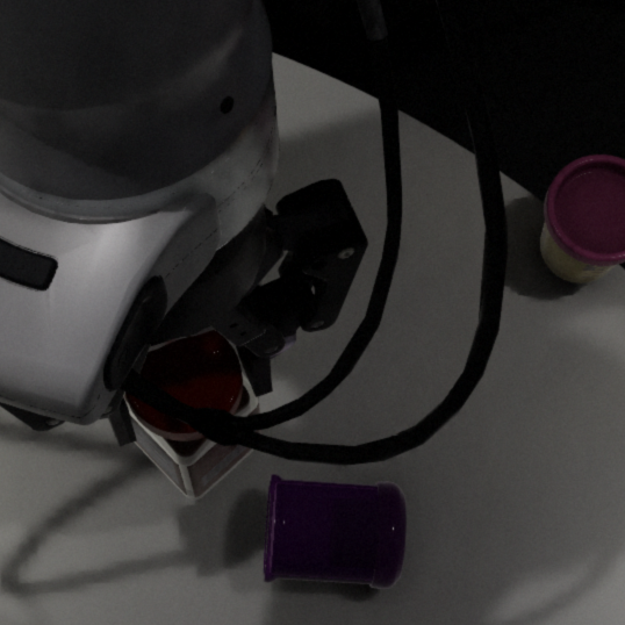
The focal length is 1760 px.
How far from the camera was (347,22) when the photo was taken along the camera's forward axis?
1.647 m

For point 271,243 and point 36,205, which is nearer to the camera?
point 36,205

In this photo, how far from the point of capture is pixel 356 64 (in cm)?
163.6

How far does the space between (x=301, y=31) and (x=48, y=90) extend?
1255 mm

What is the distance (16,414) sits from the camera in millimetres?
599

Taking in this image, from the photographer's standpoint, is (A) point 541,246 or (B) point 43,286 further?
(A) point 541,246

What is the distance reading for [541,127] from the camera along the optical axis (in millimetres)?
1629

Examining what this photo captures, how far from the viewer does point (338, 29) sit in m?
1.644

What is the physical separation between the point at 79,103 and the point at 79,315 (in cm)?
6.8

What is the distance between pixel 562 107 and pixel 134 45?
1277 mm

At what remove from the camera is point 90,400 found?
0.456 meters

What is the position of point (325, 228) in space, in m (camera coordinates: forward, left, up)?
(0.587, -0.004, 0.028)

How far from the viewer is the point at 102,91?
0.406 meters

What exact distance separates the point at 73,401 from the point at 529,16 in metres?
1.270

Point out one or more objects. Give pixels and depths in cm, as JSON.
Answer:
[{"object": "purple container", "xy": [337, 548], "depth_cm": 74.1}]

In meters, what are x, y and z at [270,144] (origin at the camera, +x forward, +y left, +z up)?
(0.487, 0.012, 0.046)

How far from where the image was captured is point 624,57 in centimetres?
165.3
